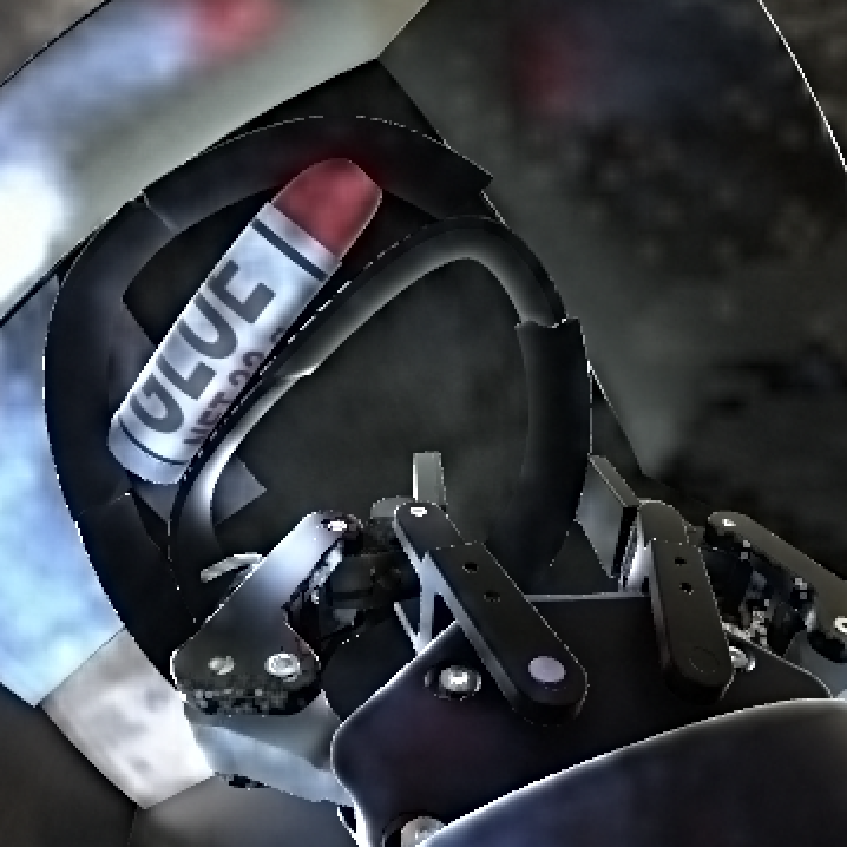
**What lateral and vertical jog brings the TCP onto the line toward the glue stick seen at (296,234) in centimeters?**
Approximately 6.5 centimeters left and 7.8 centimeters up.

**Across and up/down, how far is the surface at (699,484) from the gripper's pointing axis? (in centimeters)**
Aligning the claw with the surface at (699,484) in the end effector's frame takes 8.6 centimeters right and 1.4 centimeters down.

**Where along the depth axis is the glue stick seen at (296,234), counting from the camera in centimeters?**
Around 15.0 centimeters.

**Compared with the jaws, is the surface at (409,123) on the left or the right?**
Easy: left.

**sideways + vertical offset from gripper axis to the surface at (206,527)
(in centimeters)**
Needs 11.4 centimeters left and 3.0 centimeters down to point at the surface at (206,527).

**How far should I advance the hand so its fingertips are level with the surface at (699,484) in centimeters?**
2.1 centimeters ahead.

